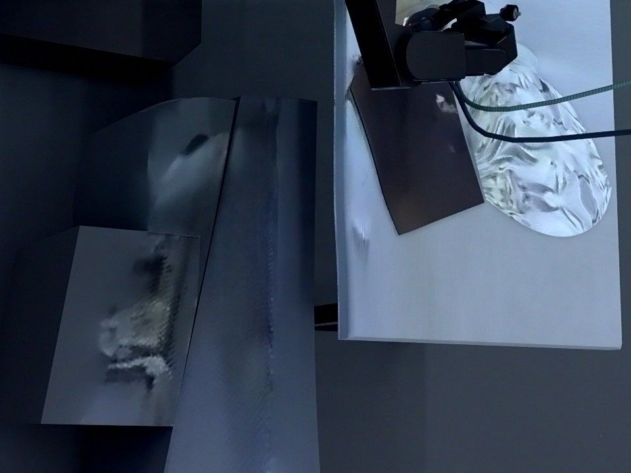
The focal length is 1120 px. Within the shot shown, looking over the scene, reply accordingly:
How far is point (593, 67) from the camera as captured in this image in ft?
8.50

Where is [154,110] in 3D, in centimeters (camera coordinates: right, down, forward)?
(-34.7, -27.2, 241.4)

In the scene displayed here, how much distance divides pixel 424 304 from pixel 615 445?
150.7 cm

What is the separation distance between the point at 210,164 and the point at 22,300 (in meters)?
0.51

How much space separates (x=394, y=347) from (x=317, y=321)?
2.199 ft

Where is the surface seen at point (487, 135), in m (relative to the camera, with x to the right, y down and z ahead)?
(0.334, -0.196, 2.169)

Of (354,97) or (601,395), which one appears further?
(601,395)

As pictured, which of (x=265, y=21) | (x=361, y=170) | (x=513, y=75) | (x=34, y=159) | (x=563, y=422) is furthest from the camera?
(x=563, y=422)

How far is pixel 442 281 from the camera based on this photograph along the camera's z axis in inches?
90.19

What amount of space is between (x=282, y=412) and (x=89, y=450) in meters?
0.53

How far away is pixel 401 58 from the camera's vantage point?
1.84 meters

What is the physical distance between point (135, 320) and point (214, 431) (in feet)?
0.93

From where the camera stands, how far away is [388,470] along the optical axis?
3044 mm

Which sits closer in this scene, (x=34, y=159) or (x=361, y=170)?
(x=361, y=170)

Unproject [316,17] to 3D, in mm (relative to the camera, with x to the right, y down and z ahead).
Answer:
(3, -610, 3111)

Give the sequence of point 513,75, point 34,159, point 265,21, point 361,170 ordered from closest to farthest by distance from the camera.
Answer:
point 361,170, point 513,75, point 34,159, point 265,21

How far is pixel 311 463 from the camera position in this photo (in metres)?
2.40

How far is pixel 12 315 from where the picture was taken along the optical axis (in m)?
2.49

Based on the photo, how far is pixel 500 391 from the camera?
3277 mm

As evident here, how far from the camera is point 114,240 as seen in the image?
2.26 metres

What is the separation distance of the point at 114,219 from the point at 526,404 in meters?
1.47

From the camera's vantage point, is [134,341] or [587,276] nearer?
[134,341]

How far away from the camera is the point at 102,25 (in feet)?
8.22
